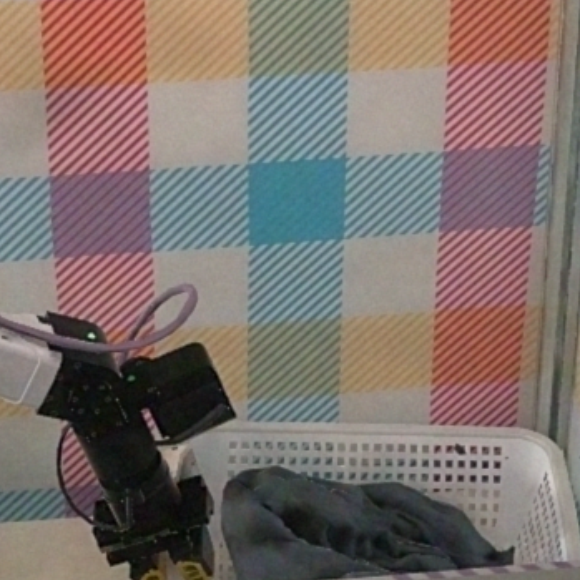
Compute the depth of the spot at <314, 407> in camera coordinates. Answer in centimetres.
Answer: 257 cm
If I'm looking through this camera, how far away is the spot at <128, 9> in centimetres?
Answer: 231 cm
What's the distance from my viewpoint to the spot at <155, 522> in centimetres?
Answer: 224 cm
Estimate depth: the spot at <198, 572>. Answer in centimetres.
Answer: 229 cm
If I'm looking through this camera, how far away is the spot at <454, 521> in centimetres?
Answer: 245 cm
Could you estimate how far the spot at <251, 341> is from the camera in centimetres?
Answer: 252 cm
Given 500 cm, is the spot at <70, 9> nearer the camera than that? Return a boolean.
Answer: true
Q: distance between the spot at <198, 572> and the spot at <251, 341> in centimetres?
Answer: 30 cm
